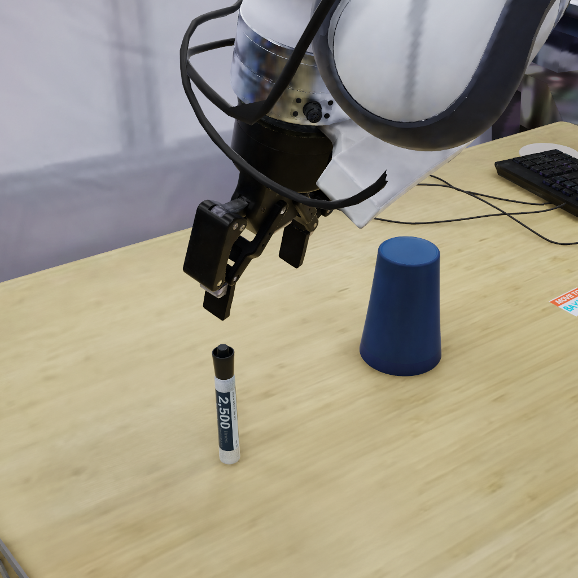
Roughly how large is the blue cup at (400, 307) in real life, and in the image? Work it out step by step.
True size ~ 13.9 cm
Edge pixels: (400, 236), (400, 375)
Apparent size = 375 - 236 = 139 px
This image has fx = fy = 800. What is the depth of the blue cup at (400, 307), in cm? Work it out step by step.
Distance from the camera = focal length * true size / apparent size = 800 * 13.9 / 139 = 80.0 cm
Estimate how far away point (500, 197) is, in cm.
115.3
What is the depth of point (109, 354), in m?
0.84
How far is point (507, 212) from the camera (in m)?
1.11
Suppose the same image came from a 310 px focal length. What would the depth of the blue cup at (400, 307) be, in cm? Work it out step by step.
Distance from the camera = focal length * true size / apparent size = 310 * 13.9 / 139 = 31.0 cm
